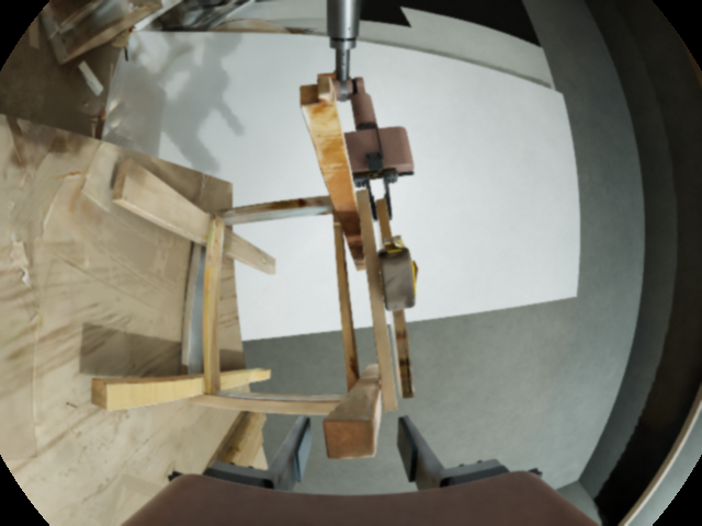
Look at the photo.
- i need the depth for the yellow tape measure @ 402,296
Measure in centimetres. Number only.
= 31.6
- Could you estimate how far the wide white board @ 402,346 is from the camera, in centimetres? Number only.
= 37.9
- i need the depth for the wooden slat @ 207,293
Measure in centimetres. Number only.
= 35.1
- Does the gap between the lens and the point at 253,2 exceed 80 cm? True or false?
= True
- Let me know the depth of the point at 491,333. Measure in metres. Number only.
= 1.514
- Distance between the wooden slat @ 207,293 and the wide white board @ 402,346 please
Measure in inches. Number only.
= 11.3
